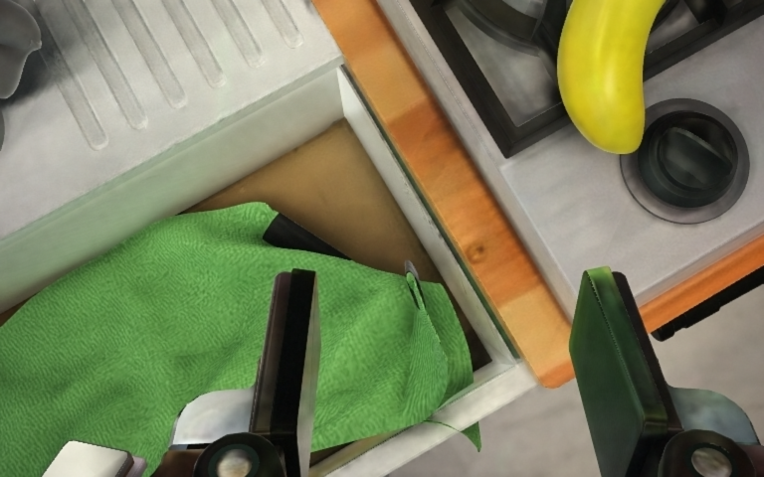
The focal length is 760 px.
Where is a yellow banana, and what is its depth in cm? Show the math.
Location: (609, 97)
Edge pixels: (557, 63), (642, 77)
Span in pixels = √((642 − 557)² + (77 − 63)²) = 86 px
Physical span ≈ 2.9 cm
Depth = focal length × physical span / span in pixels = 760 × 2.9 / 86 = 25.6 cm
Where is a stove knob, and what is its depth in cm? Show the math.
Location: (682, 140)
Edge pixels: (672, 205), (703, 113)
Span in pixels = √((703 − 672)² + (205 − 113)²) = 97 px
Physical span ≈ 3.7 cm
Depth = focal length × physical span / span in pixels = 760 × 3.7 / 97 = 29.0 cm
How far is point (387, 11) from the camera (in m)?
0.32
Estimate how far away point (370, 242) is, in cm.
39.4
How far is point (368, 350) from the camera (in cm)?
34.0
